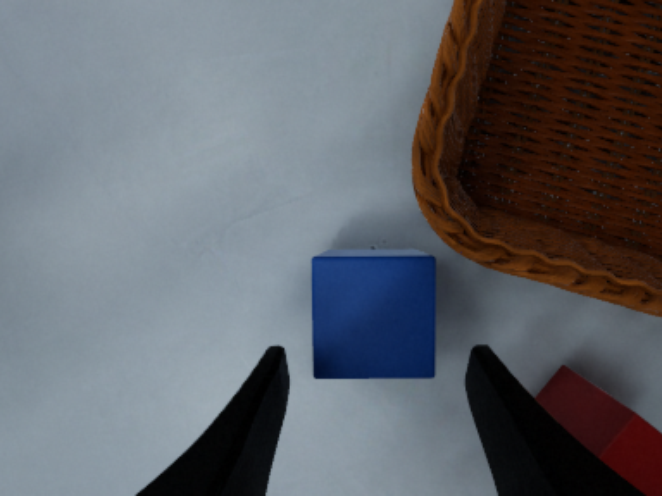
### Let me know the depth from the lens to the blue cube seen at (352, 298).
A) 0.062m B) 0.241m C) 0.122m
C)

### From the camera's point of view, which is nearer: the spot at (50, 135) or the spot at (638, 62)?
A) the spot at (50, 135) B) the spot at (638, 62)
B)

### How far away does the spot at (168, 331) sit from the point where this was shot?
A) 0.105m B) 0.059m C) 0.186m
C)

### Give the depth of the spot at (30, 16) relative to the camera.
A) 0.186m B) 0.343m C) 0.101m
A)

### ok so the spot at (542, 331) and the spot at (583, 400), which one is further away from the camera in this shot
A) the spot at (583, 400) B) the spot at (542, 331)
B)

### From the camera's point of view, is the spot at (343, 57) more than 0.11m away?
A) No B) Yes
B)

